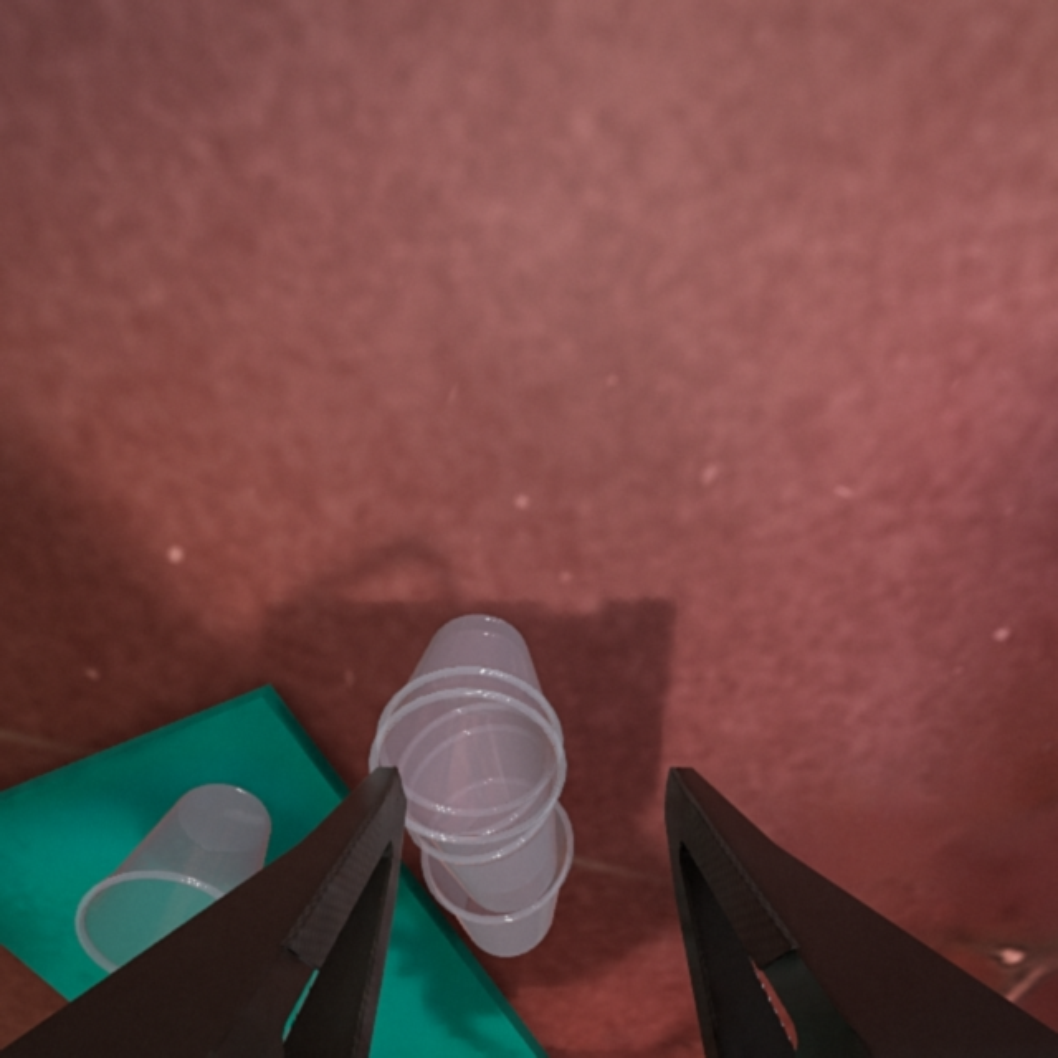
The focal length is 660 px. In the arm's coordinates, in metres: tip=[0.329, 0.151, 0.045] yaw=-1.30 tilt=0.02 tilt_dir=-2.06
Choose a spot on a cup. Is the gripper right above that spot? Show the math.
Cup: at (490, 638)
Going straight down, the gripper lands at: (531, 703)
Gap right in the picture: about -0.009 m
Gap up in the picture: about 0.019 m
Picture right, in the arm's axes = (cos(yaw), sin(yaw)) = (cos(-1.30), sin(-1.30)) = (0.267, -0.964)
Picture up, in the arm's axes = (-sin(yaw), cos(yaw)) = (0.964, 0.267)
Move = gap right * picture right + gap up * picture up = -0.009 * (0.267, -0.964) + 0.019 * (0.964, 0.267) = (0.016, 0.014) m
Goal = tip + move = (0.329, 0.151) + (0.016, 0.014) = (0.345, 0.165) m
Length of the move = sqrt(0.016^2 + 0.014^2) = 0.021 m
Lined up (within 0.02 m)? 0.021 >= 0.02, so no
